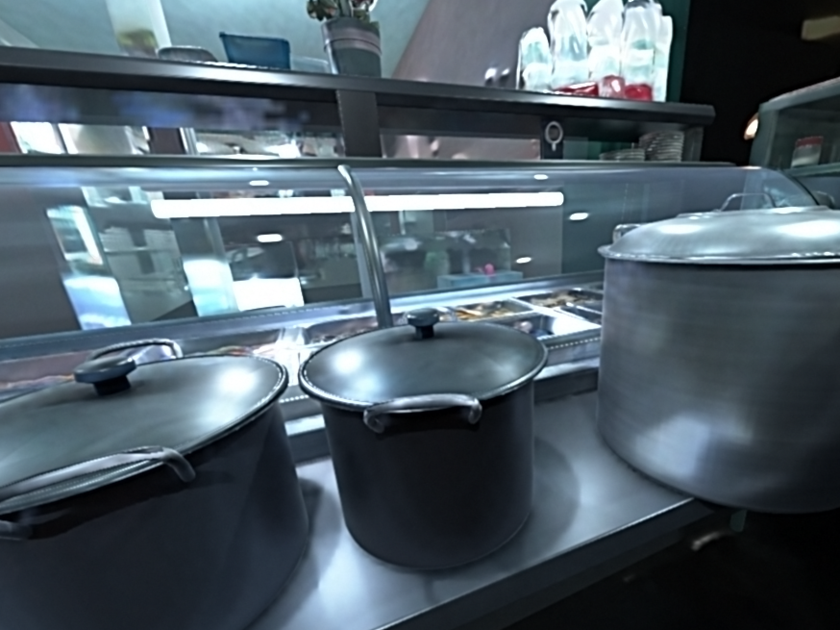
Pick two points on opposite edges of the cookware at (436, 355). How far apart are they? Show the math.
Real size ≈ 27.8 cm
Edge pixels: (299, 367), (545, 346)
Size in pixels = sqrt((545 - 299)^2 + (367 - 346)^2) = 247 px
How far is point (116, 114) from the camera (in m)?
0.84
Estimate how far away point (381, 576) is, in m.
0.38
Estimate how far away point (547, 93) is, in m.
1.00
